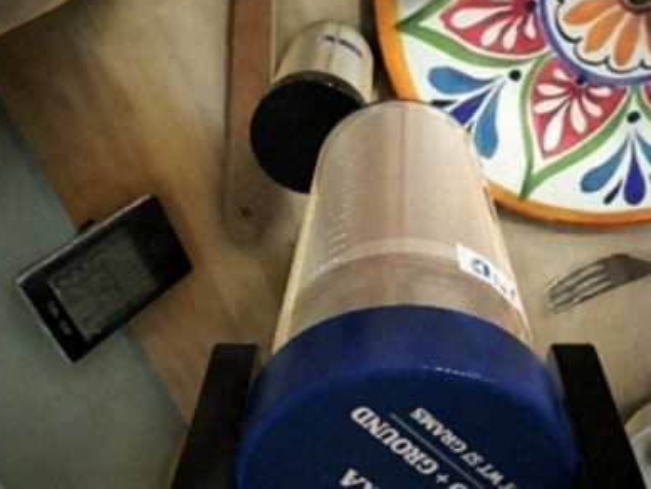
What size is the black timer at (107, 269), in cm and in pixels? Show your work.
Real size ≈ 9.1 cm
Opposite edges: (39, 324), (170, 221)
Size in the image = √((170 − 39)² + (324 − 221)²) = 167 px
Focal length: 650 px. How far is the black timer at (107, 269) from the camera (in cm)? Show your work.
Depth = focal length × real size / size in the image = 650 × 9.1 / 167 = 35.4 cm
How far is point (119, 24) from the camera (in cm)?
34.2
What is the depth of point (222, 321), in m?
0.446
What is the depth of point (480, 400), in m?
0.083
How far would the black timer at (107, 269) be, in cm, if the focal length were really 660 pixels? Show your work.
Depth = focal length × real size / size in the image = 660 × 9.1 / 167 = 36.0 cm
